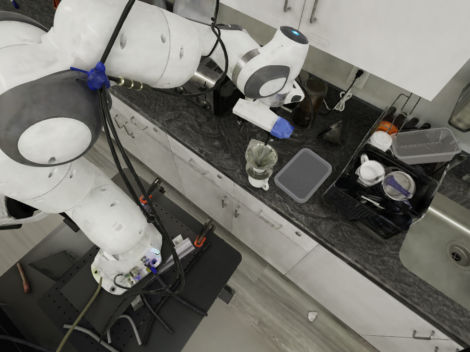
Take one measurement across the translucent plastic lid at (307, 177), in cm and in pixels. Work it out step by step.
True size: about 15.1 cm
Edges: (288, 162), (318, 187)
Apparent size = sqrt((318 - 288)^2 + (187 - 162)^2) = 39 px
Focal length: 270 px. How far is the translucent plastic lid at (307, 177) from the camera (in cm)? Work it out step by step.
Distance from the camera = focal length * true size / apparent size = 270 * 15.1 / 39 = 104.5 cm
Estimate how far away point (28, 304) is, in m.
0.83
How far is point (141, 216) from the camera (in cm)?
55.7
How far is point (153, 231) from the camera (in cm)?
82.7
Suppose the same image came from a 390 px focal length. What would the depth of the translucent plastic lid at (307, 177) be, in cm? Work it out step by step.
Distance from the camera = focal length * true size / apparent size = 390 * 15.1 / 39 = 151.0 cm
